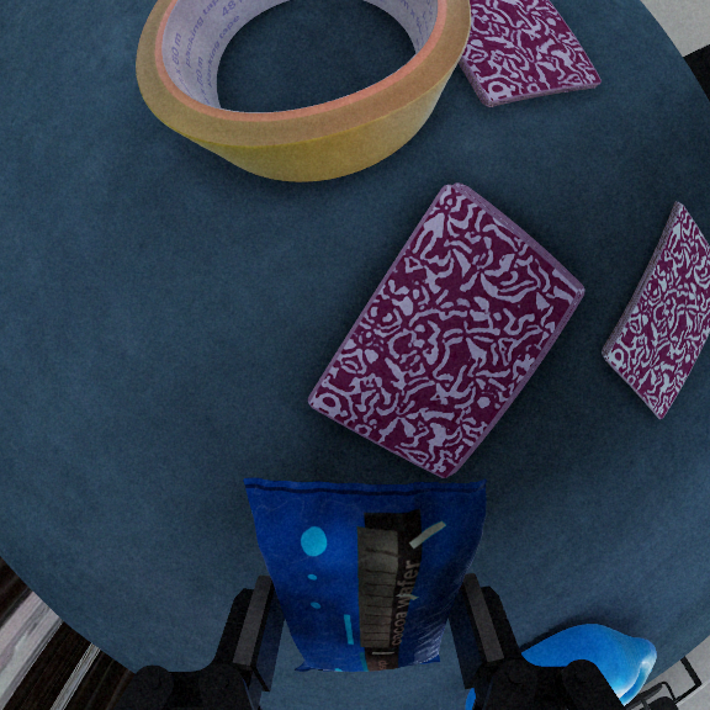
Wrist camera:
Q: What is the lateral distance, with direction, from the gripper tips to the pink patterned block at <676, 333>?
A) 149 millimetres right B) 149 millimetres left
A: A
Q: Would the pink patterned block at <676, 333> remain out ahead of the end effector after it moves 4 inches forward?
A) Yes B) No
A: B
